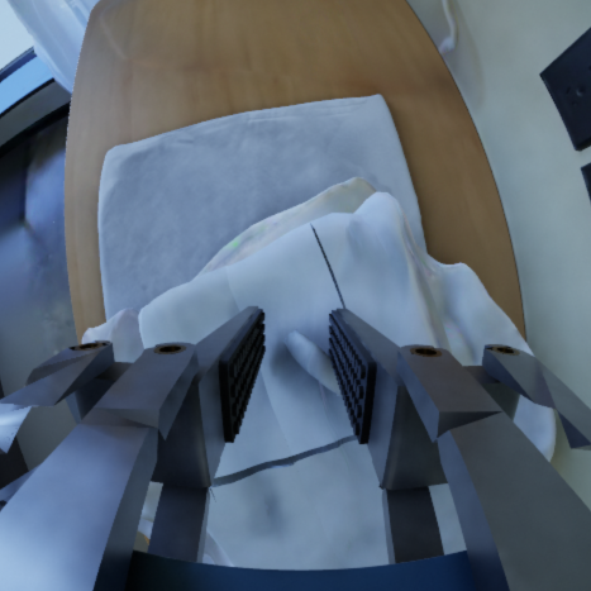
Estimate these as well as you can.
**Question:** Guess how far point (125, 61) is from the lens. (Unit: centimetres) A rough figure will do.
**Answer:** 34 centimetres

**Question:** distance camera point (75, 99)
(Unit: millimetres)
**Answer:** 340 millimetres

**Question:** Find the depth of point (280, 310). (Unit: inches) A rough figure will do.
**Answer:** 6 inches

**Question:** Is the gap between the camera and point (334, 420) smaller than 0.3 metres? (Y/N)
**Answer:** Y

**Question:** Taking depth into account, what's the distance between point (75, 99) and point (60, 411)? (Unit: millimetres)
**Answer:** 1301 millimetres

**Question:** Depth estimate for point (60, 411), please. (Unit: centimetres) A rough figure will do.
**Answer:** 106 centimetres

